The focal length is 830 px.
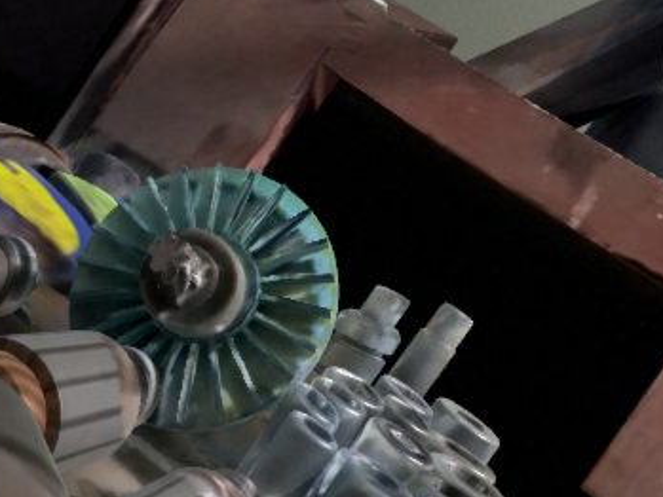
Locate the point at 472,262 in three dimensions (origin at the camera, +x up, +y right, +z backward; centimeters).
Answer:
(-1.8, 18.2, -107.2)

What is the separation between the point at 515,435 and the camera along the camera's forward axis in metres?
1.033

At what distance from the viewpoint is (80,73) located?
4.208 ft

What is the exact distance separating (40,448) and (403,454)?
0.559ft

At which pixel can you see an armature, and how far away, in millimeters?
(247, 239), 265 millimeters

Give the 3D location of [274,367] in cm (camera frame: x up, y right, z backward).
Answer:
(-3.6, -1.7, -25.2)

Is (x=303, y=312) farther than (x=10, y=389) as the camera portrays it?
Yes

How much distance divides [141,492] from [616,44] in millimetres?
380

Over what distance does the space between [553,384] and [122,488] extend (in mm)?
879

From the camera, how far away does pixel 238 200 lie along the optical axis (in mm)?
262

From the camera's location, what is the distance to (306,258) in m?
0.261

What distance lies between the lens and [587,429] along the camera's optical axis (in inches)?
39.67

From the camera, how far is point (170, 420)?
250 mm

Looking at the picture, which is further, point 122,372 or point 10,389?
point 122,372

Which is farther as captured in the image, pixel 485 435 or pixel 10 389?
pixel 485 435

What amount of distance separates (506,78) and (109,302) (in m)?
0.326

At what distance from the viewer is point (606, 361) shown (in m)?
1.009

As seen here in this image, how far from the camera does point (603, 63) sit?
465 mm
